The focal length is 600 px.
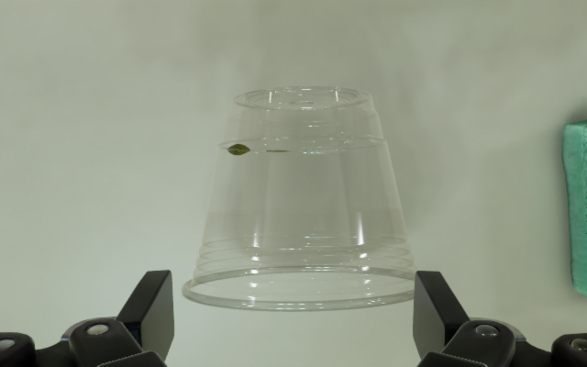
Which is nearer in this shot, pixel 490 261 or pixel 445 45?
pixel 445 45

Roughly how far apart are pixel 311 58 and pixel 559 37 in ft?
0.352

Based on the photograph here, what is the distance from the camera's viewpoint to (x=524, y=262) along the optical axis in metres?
0.282

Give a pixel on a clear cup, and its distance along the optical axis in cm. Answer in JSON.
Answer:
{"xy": [321, 185], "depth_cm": 19.7}

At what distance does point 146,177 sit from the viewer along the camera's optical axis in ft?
0.885

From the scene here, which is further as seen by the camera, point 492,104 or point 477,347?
point 492,104

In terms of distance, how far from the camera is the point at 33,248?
27.7 cm

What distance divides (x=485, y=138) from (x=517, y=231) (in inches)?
1.88

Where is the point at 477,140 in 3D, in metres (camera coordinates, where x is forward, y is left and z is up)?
(0.268, -0.083, 0.019)

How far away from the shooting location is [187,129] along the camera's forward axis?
0.869 ft

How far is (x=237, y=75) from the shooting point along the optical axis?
10.22 inches

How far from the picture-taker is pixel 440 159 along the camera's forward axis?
269 mm

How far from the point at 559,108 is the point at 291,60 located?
0.121 meters

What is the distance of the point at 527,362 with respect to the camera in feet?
0.418

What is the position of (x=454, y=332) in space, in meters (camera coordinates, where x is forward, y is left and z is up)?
(0.138, -0.037, -0.035)

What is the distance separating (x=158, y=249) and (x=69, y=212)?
44 mm

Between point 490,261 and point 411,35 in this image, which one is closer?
point 411,35

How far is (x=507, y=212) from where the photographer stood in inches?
10.85
